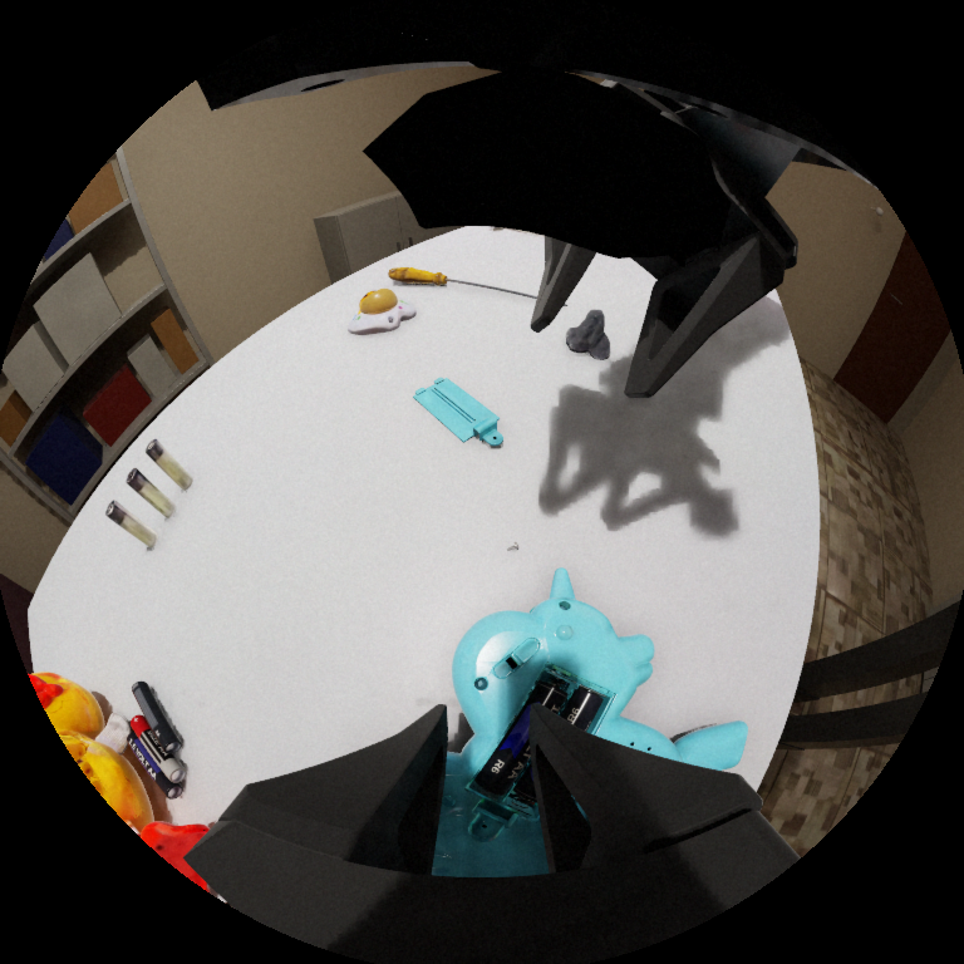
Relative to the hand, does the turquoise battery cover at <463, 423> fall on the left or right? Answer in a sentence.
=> That's left.
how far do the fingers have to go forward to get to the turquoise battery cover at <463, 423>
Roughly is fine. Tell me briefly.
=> Approx. 12 cm.
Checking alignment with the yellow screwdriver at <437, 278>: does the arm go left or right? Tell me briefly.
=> left
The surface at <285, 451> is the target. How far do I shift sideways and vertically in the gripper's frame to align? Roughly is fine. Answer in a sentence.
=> Shift 14 cm left and 10 cm up.
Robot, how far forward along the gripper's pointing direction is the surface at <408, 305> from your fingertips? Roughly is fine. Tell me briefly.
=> Approx. 20 cm.
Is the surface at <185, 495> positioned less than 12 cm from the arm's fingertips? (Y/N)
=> N
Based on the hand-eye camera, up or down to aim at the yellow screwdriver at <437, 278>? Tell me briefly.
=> Up, in the image.
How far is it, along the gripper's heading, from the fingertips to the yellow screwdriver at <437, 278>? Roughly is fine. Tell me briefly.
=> About 24 cm, forward only.
